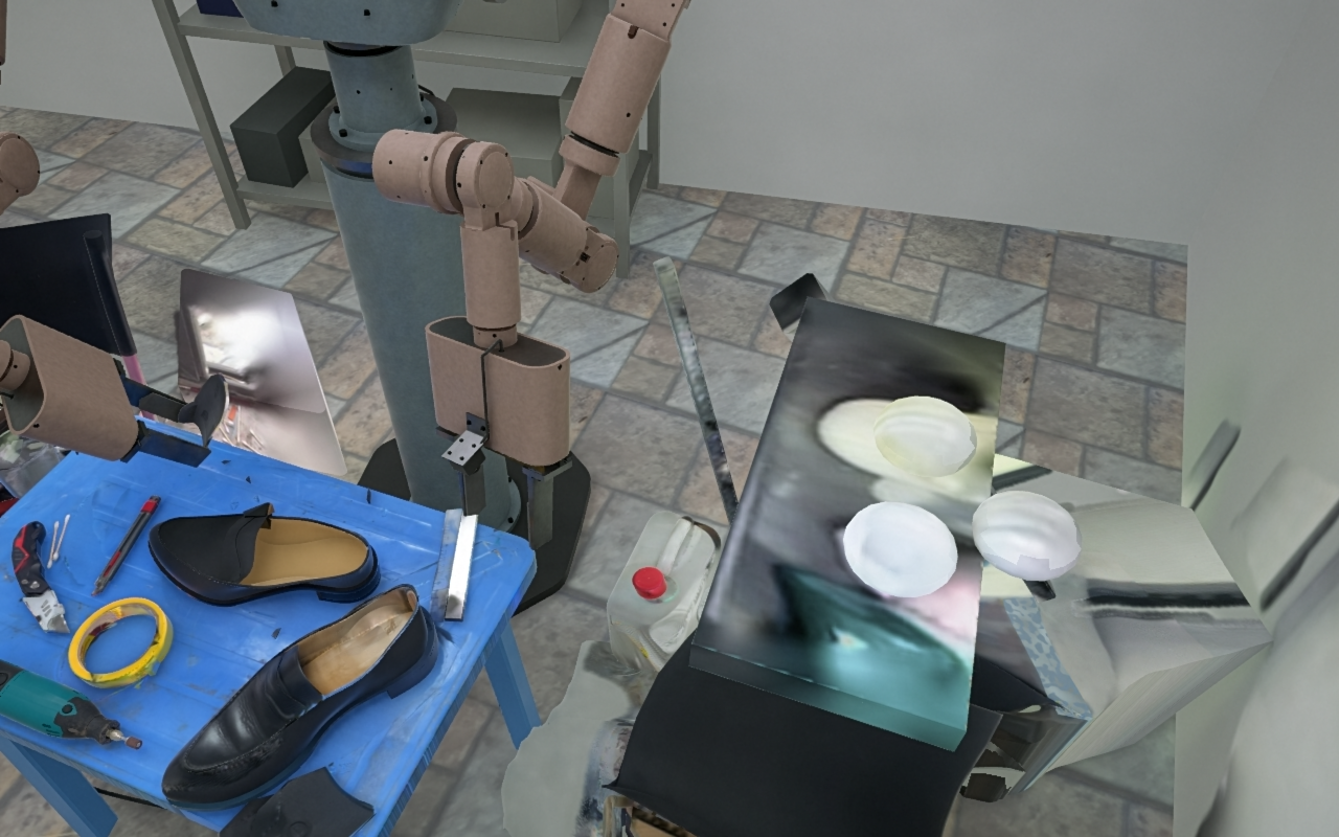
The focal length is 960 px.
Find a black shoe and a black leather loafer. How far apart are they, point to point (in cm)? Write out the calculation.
Black shoe: at (296, 545), depth ~ 112.9 cm
Black leather loafer: at (253, 721), depth ~ 94.7 cm
Offset in the image plane ~ 15.3 cm
Depth offset = 112.9 - 94.7 = 18.2 cm
Distance = sqrt(offset in the image plane**2 + depth offset**2) = sqrt(15.3**2 + 18.2**2) = 23.8 cm
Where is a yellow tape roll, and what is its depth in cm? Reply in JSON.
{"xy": [76, 646], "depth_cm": 104.2}
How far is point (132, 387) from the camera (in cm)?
102.9
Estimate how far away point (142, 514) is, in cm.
118.0
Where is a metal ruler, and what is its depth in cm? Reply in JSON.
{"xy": [454, 520], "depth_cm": 119.0}
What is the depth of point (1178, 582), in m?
1.37
